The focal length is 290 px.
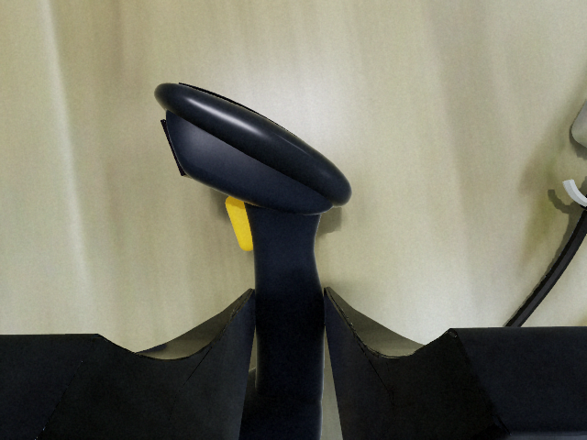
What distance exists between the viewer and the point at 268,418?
127 millimetres

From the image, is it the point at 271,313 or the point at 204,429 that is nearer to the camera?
the point at 204,429

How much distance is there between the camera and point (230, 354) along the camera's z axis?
0.317 ft

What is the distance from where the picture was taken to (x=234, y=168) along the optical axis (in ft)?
0.378

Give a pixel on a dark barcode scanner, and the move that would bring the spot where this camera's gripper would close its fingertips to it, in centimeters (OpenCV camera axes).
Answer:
[226, 144], offset (-2.4, -6.1, -2.8)

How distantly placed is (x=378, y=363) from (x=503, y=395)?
0.036 metres

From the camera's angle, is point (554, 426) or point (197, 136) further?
point (197, 136)

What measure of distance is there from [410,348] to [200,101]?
105 mm

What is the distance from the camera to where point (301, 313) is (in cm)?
13.1

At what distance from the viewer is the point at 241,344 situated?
0.369 feet

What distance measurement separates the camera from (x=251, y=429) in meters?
0.127

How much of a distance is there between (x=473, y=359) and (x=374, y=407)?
1.72 inches

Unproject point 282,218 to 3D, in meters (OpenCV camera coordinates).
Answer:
(-0.005, -0.001, 0.127)

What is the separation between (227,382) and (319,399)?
6.5cm

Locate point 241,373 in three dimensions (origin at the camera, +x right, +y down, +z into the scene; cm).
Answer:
(-2.0, 6.0, 11.3)

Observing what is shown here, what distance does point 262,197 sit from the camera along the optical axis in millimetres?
118

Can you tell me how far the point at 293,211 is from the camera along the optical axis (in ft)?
0.403

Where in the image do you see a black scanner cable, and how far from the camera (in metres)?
[559, 264], 0.165 metres

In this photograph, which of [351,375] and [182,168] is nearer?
[351,375]
